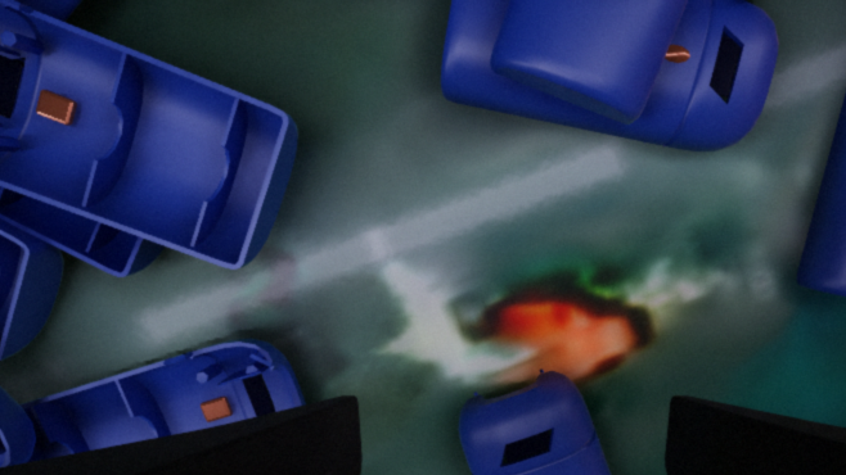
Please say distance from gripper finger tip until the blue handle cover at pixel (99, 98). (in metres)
0.140 m.
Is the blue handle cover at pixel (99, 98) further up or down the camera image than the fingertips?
Up.
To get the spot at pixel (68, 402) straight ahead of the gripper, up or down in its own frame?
Down.
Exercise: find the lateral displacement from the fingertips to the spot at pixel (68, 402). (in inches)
Left 5.5 in.
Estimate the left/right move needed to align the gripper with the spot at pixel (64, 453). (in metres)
Left 0.145 m.
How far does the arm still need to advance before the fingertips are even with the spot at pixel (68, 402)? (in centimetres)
6.7 cm.
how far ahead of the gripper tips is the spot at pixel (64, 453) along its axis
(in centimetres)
6.9 cm.
